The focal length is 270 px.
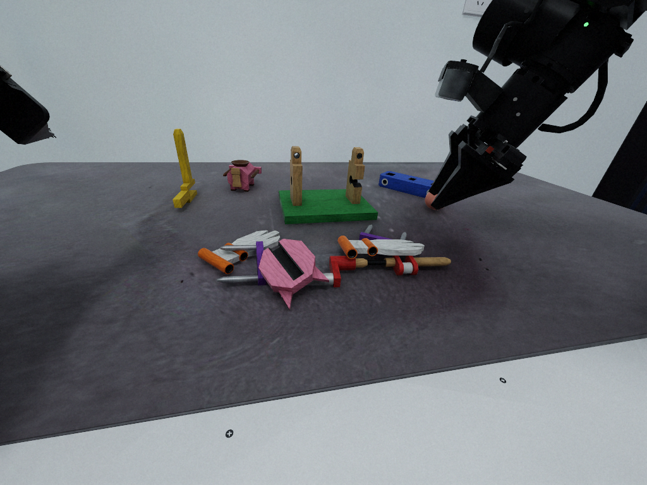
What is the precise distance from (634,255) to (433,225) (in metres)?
0.305

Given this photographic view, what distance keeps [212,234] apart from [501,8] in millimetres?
432

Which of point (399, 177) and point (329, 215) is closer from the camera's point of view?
point (329, 215)

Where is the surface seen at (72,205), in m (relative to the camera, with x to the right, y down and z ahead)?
(-0.442, -0.065, 0.470)

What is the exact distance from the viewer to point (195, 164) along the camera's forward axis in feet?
2.461

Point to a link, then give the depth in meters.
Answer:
[260,251], 0.335 meters

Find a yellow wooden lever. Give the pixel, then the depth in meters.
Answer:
[186, 196], 0.490 meters

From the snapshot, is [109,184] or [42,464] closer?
[42,464]

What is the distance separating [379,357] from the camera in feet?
0.763

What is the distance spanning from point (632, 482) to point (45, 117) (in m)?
0.447

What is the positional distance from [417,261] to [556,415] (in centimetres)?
18.6

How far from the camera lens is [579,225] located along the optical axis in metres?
0.516

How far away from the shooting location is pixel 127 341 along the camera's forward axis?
9.18 inches

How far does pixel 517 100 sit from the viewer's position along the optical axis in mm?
264

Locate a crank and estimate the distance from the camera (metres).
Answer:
[411,269], 0.332 metres

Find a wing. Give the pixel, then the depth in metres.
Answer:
(376, 244), 0.354 metres

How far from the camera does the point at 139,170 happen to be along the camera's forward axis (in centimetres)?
67.4

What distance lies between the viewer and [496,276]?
1.152 ft

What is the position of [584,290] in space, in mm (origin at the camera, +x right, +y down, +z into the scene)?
(329, 60, 335)

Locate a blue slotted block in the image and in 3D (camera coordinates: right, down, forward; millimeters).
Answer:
[400,184], at (183, -138, 628)

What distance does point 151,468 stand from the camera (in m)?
0.159

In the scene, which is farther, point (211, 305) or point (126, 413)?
point (211, 305)
